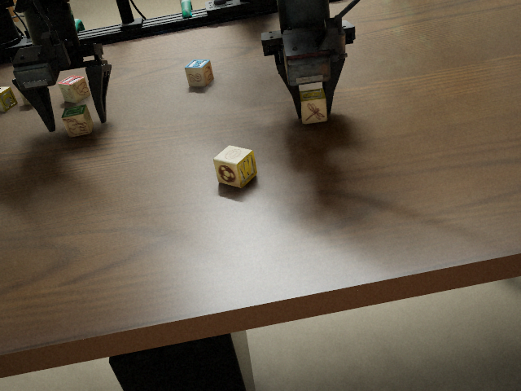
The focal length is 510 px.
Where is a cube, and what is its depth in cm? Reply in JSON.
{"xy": [317, 97], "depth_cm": 60.5}
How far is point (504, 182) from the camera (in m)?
0.47
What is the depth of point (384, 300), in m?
0.41
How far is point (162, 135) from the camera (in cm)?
64.9
